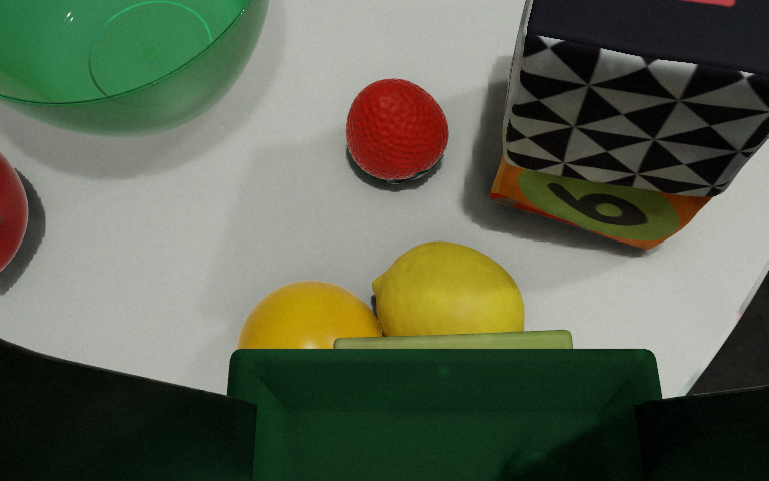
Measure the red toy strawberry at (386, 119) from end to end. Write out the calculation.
Actual size ≈ 4.7 cm
Edge pixels: (364, 89), (426, 172)
Size in the image = √((426 − 364)² + (172 − 89)²) = 104 px
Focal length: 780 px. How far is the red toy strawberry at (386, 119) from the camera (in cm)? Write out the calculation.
Distance from the camera = focal length × actual size ÷ size in the image = 780 × 4.7 ÷ 104 = 35.2 cm
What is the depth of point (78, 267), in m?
0.357
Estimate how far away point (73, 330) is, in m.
0.347
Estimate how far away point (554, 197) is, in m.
0.329
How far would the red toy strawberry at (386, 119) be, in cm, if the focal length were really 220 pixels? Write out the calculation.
Distance from the camera = focal length × actual size ÷ size in the image = 220 × 4.7 ÷ 104 = 9.9 cm
